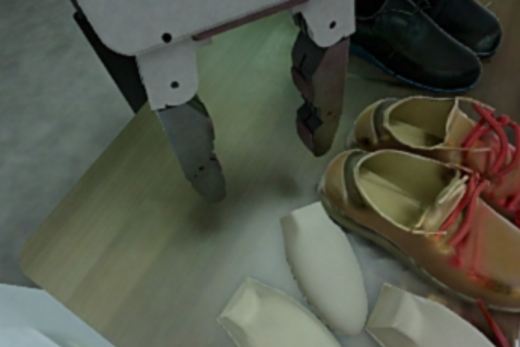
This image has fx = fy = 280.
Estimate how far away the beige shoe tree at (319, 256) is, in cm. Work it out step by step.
Physical span ≈ 14.4 cm
Endpoints: (298, 208), (354, 334)
Span in the image = √((354 - 298)² + (334 - 208)²) = 138 px
Distance = focal length · physical span / span in the image = 280 · 14.4 / 138 = 29.2 cm
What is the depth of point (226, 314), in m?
0.28
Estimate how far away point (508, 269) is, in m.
0.28
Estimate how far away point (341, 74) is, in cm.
21.8
